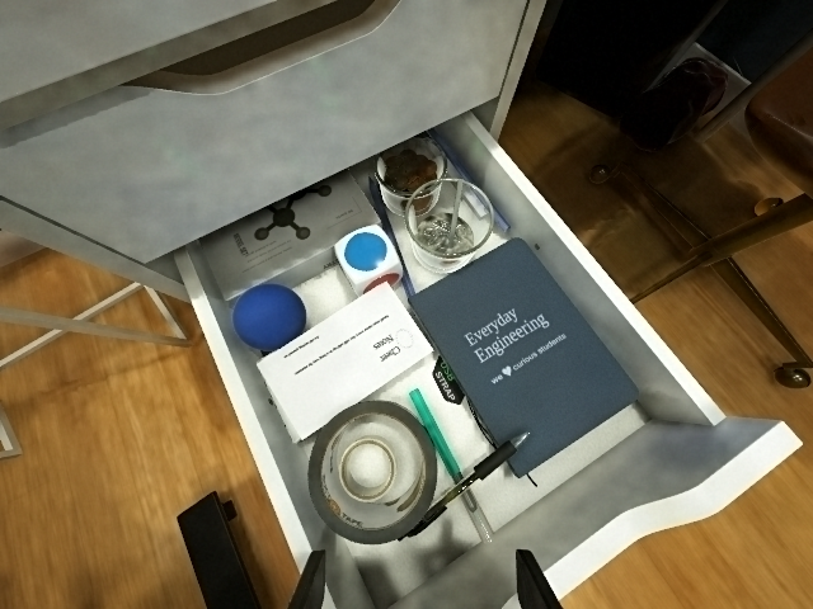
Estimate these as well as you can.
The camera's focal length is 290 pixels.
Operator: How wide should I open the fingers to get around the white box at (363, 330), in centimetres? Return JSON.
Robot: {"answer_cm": 7.9}
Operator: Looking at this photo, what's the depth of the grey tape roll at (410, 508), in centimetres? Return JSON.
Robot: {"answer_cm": 21.6}
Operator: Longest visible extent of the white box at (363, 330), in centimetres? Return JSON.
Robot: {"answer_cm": 13.8}
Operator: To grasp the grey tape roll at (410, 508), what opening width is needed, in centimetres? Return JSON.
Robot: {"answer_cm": 9.9}
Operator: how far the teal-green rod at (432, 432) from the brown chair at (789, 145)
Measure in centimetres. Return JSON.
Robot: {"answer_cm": 55.9}
